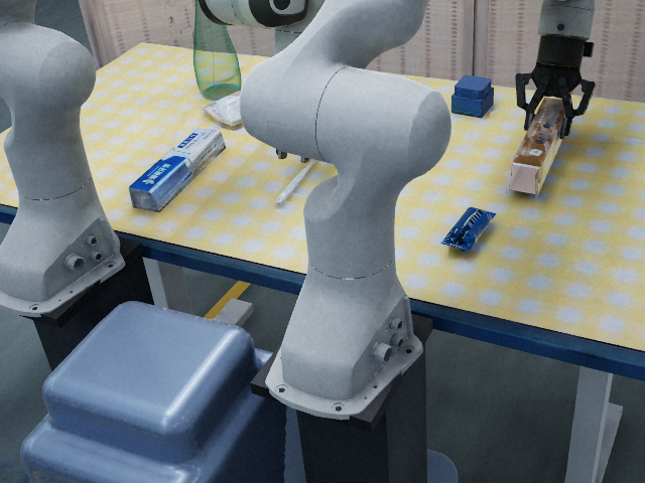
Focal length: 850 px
Input: From this vantage point, how far off is the brown box @ (542,146)? Reply in plain English.
Output: About 1.42 m.
Input: How far is the small blue block @ (477,103) from me, looking through this camera? Reply in plain English.
Output: I'd estimate 1.64 m.
Input: Please compute the straight-line distance between the brown box @ (542,146) and the point at (354,464). Reply in plain English.
Output: I'd say 0.61 m.
Input: Which is closer: the point at (494,164), the point at (354,464)? Reply in plain English.
Output: The point at (354,464) is closer.
Input: I want to know how far the point at (105,245) is from the camera. Reply in plain English.
Output: Roughly 1.32 m from the viewpoint.
Input: Find how much deeper the point at (209,176) is than the point at (369,407) in this image. Reply in plain English.
Output: Approximately 0.51 m.
